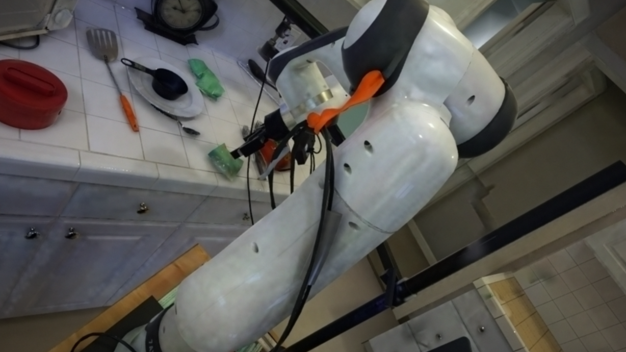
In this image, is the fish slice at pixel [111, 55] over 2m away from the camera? nope
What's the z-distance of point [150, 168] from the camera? 0.818m.
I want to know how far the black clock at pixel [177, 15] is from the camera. The depth is 1.119m.
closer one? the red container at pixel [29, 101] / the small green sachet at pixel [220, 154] The nearer one is the red container.
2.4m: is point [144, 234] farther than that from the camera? nope
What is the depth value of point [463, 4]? Close to 1.181m.
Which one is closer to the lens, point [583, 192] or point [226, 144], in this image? I'd say point [583, 192].
